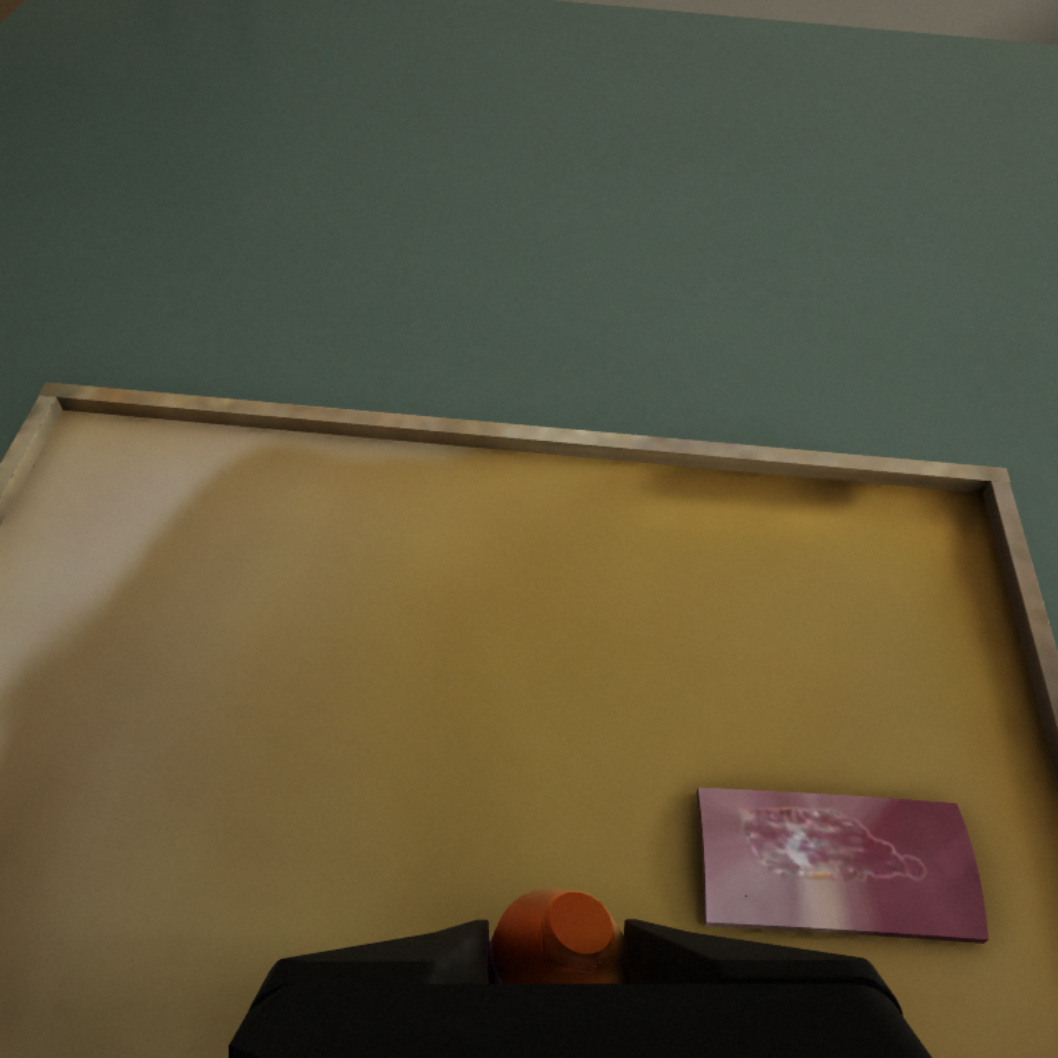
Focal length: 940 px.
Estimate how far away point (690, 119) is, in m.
0.56
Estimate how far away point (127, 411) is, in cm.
30.9
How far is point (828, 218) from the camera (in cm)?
49.8
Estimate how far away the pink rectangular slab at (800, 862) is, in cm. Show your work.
Real span ~ 6.4 cm
Edge pixels: (702, 856), (977, 873)
Span in the image = sqrt((977 - 702)**2 + (873 - 856)**2) = 276 px
Distance = focal length * real span / span in the image = 940 * 6.4 / 276 = 21.8 cm
